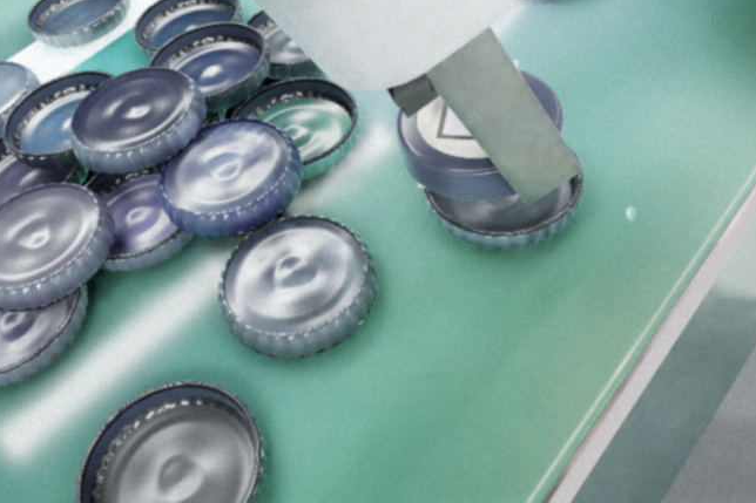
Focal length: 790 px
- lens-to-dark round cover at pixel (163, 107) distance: 31.1 centimetres.
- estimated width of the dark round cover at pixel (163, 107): 5.5 centimetres.
